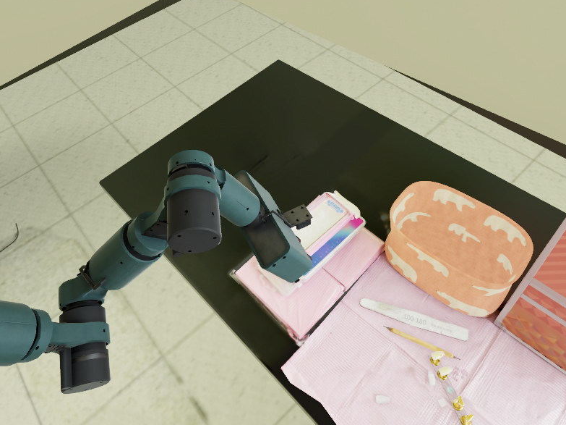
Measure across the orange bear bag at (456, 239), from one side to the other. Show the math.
True size: about 17.7 cm
Edges: (425, 291), (480, 202)
Apparent size = sqrt((480 - 425)^2 + (291 - 202)^2) = 105 px
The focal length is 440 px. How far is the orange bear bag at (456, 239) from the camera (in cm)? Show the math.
Depth = focal length * true size / apparent size = 440 * 17.7 / 105 = 74.2 cm
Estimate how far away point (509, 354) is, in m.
0.70
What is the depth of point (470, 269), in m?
0.79
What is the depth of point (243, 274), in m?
0.82
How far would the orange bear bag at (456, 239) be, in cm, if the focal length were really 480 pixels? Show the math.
Depth = focal length * true size / apparent size = 480 * 17.7 / 105 = 80.9 cm
